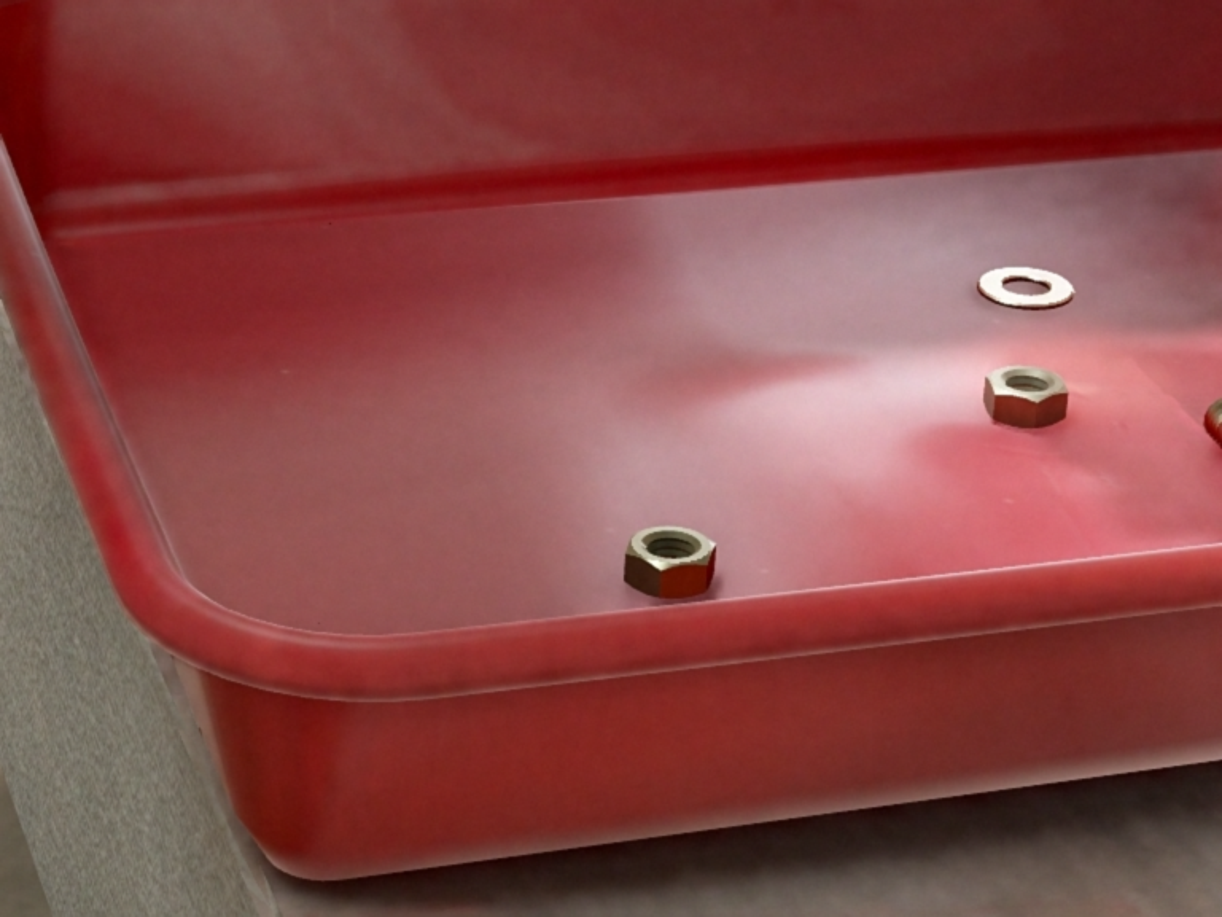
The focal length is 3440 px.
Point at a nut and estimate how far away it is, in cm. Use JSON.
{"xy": [1047, 405], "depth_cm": 54.5}
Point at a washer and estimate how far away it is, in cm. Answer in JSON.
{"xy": [993, 282], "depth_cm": 59.6}
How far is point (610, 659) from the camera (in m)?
0.399
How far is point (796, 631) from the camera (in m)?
0.405
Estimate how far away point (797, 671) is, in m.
0.419
